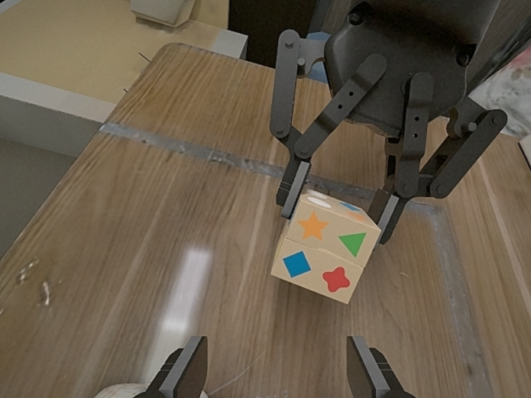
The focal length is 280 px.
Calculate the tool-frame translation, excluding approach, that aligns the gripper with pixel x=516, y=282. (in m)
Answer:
0.297 meters right and 0.043 meters down
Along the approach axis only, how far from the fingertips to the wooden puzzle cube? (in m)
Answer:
0.021 meters
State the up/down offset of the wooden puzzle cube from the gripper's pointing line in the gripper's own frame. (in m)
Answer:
0.052 meters up
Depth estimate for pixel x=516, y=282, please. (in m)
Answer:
0.350 meters
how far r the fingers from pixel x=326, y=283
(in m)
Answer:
0.045 meters
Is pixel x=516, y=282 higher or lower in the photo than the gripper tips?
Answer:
higher
